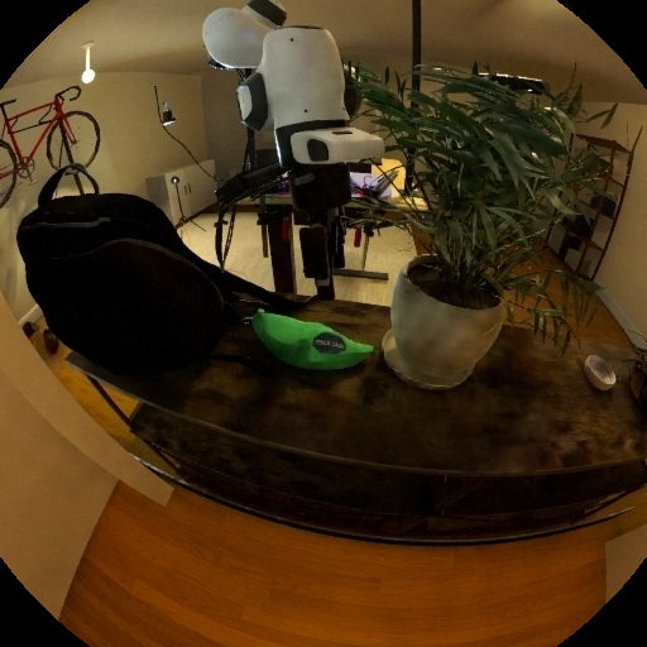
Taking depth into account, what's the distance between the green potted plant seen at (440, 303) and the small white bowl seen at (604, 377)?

52 cm

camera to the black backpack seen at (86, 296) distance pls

22 cm

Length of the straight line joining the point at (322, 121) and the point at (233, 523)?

119 cm

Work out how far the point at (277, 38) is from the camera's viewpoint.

17 cm

